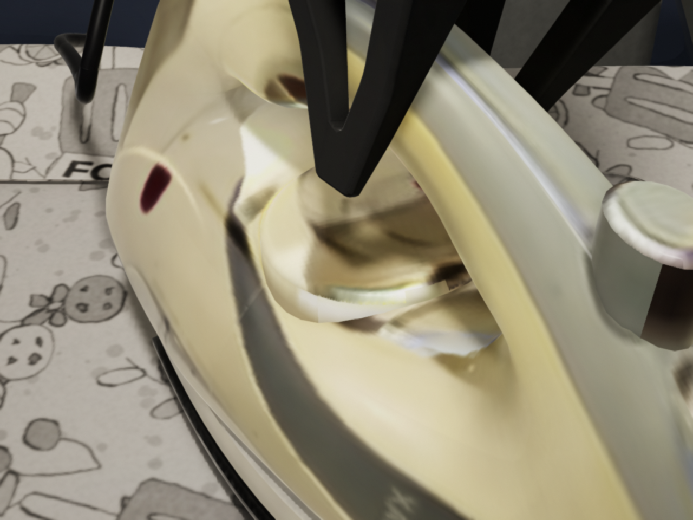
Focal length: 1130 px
The black iron power cord at (83,92) is at a depth of 355 millimeters.
The spot at (80,202) is at a depth of 454 millimeters.
The spot at (385,480) is at a depth of 273 millimeters.
The spot at (525,516) is at a depth of 248 millimeters.
The spot at (204,464) is at a depth of 351 millimeters.
The spot at (400,197) is at a depth of 309 millimeters.
Between the spot at (622,103) and the spot at (623,359), the one lying at greater depth is the spot at (622,103).
